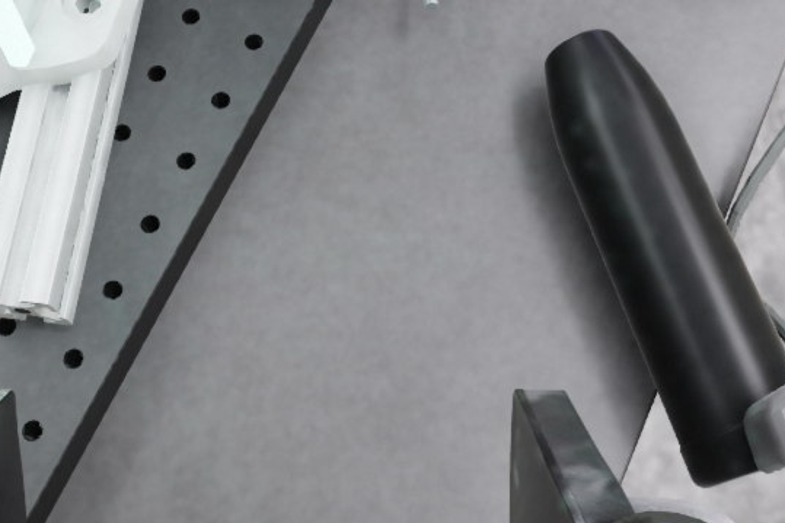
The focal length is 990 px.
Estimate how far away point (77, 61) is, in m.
0.313
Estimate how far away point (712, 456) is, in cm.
28.3
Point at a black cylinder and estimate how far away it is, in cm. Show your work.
Position in the image: (632, 204)
Opposite edges: (588, 30), (767, 473)
Size in the image = √((767 - 588)² + (473 - 30)²) = 478 px
True size ≈ 14.9 cm
Depth = focal length · true size / size in the image = 990 · 14.9 / 478 = 30.9 cm
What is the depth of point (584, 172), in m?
0.317
